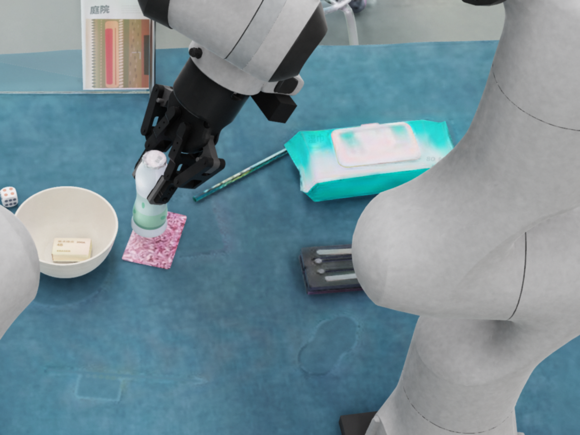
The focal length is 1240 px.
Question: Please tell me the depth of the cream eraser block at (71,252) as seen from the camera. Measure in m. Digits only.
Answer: 1.39

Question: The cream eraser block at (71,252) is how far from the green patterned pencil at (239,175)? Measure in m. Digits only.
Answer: 0.24

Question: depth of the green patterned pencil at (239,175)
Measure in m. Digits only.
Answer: 1.51

